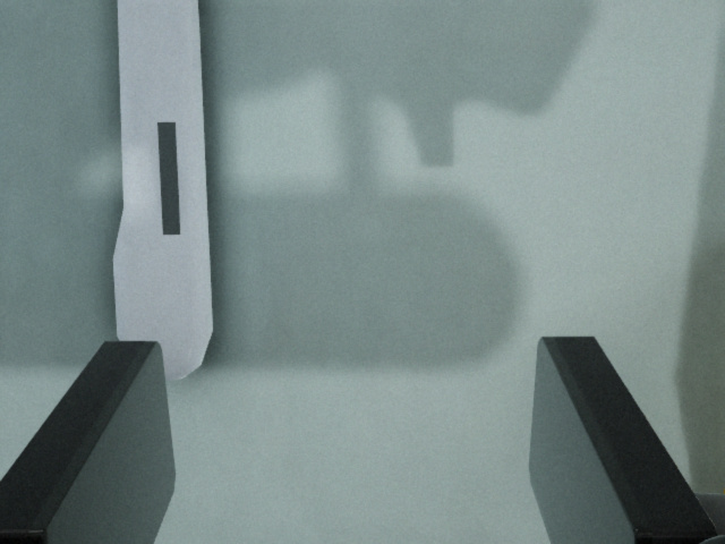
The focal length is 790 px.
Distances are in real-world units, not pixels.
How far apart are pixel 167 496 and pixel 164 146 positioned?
8.5 cm

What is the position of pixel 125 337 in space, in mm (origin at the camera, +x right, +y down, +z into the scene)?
(-50, 14, 167)

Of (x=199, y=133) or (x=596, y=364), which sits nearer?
(x=596, y=364)

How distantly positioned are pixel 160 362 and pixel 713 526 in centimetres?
6.4

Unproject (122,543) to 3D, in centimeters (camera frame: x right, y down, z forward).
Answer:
(-2.5, 2.8, 8.2)

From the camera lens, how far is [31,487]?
0.223ft

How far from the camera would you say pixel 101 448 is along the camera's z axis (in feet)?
0.249

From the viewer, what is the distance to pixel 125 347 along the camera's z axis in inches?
3.69

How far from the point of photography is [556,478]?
0.089m

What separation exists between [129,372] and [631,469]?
5.3 cm

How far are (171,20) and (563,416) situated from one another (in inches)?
4.63

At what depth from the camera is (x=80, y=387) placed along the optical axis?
0.085m

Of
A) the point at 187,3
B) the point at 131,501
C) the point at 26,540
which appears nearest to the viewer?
the point at 26,540

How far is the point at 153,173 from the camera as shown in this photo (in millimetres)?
164

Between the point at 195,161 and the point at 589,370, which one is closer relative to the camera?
the point at 589,370

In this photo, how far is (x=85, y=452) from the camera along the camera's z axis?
73mm

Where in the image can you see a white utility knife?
(150, 99)

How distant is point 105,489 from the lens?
0.077 meters
